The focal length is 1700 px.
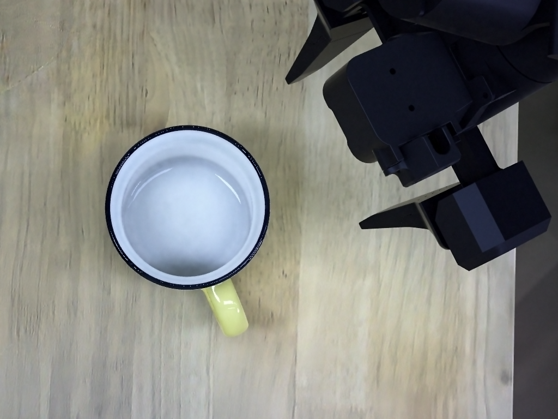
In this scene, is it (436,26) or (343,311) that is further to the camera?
(343,311)

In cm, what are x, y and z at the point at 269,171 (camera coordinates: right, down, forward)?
(-0.6, -2.4, 108.1)

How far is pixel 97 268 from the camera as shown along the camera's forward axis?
3.502 ft

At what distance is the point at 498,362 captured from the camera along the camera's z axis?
1.077 m

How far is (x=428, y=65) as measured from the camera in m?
0.830

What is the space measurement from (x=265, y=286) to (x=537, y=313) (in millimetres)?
766

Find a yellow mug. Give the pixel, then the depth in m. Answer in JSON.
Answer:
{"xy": [202, 210], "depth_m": 1.064}

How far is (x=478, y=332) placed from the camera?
107.9 centimetres

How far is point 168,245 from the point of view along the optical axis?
1.061 m

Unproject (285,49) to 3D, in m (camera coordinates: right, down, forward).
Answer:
(0.004, -0.102, 1.091)

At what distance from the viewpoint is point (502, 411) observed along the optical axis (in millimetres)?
1074

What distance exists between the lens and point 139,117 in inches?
42.51

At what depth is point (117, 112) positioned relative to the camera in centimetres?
107.9

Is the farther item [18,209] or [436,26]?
[18,209]

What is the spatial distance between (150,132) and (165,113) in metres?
0.015

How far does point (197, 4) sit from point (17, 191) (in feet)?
0.543

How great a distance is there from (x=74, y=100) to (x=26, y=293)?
0.125 m
